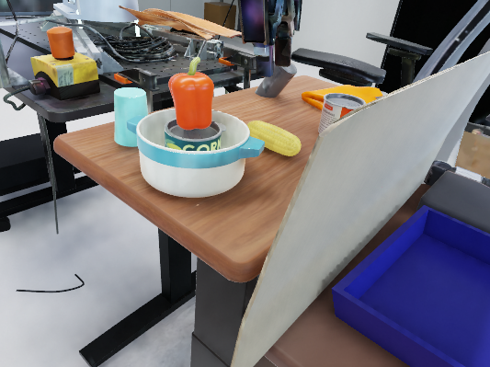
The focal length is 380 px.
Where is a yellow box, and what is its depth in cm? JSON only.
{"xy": [55, 74], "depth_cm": 59.3}
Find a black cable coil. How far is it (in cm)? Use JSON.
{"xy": [131, 49], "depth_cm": 79.3}
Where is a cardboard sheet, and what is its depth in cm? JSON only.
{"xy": [308, 258], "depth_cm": 36.0}
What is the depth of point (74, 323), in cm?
110.8
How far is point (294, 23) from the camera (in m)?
0.52
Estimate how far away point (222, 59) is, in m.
0.87
